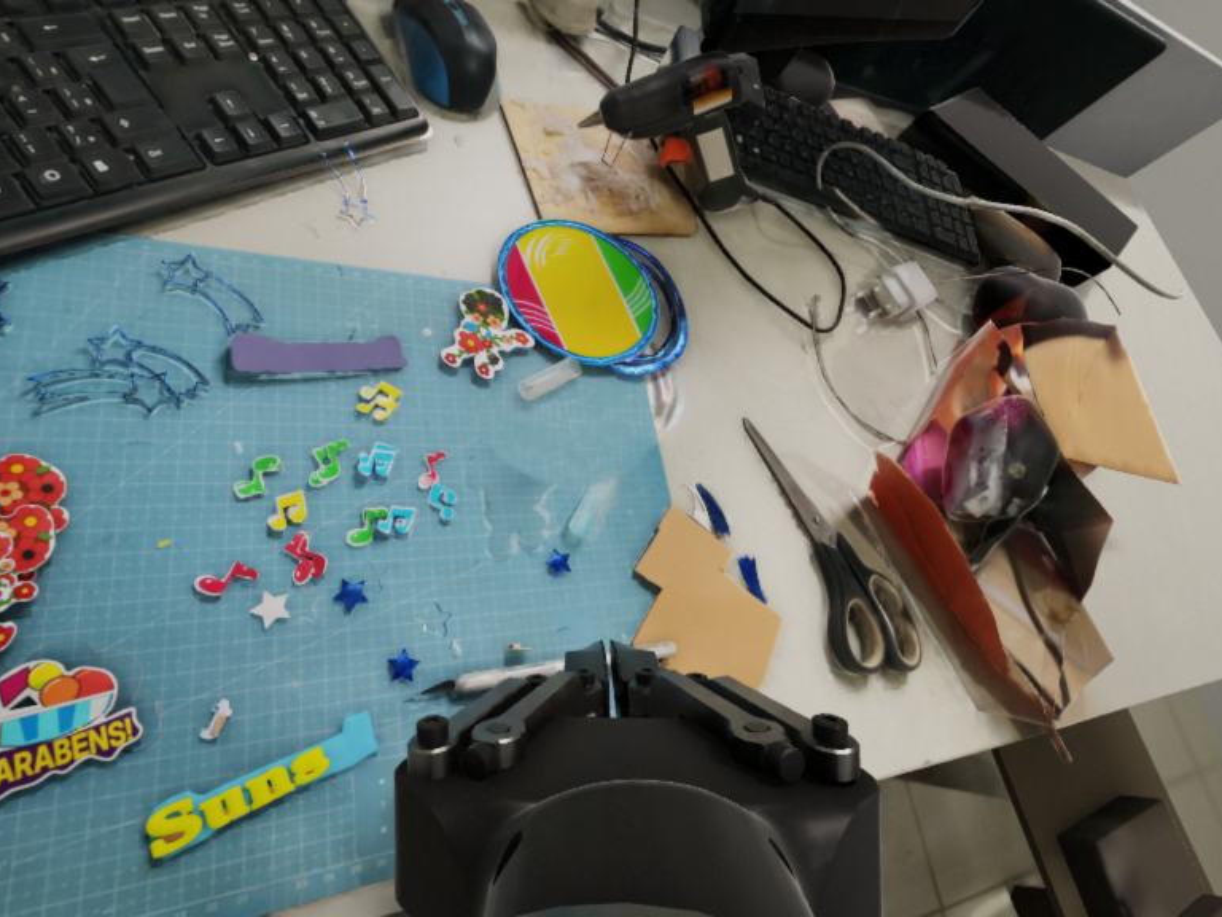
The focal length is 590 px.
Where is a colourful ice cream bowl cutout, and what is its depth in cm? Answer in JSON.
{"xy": [81, 723], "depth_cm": 21.6}
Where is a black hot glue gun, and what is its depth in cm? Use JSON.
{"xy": [702, 86], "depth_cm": 40.4}
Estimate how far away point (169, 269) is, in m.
0.287
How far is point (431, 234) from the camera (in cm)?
36.6
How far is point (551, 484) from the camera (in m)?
0.333
